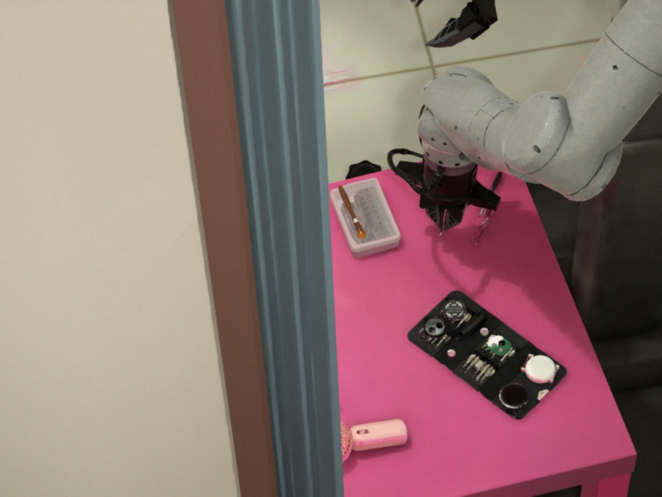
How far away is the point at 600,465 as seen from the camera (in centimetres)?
277.1

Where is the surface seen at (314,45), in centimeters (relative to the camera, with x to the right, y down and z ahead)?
(-1.3, -15.4, 157.7)

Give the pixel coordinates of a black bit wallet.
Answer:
[471, 361]

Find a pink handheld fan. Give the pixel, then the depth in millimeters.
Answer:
(382,434), 2765 millimeters

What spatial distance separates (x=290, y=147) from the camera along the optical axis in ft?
5.559

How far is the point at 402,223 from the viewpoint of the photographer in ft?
9.847

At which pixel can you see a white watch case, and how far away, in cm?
(541,365), 284.3 cm

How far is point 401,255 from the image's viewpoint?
116.87 inches

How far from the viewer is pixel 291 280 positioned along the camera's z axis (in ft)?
6.014

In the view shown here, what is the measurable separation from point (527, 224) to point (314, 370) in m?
1.039

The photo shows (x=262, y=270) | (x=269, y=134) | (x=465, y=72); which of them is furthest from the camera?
(x=465, y=72)

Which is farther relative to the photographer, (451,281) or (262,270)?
(451,281)

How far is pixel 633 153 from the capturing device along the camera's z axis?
286.6cm

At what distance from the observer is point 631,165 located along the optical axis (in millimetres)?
2888

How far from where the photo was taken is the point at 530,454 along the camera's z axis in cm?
277.9

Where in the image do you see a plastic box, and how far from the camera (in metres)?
(374, 204), 2.984 metres

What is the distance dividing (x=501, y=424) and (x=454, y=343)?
0.460 ft

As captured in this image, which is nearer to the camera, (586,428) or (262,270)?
(262,270)

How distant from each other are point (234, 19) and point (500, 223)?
1.494m

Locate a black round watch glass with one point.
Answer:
(518, 393)

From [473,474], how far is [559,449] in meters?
0.122

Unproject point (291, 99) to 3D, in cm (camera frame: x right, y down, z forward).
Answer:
(-3.1, -11.9, 166.3)
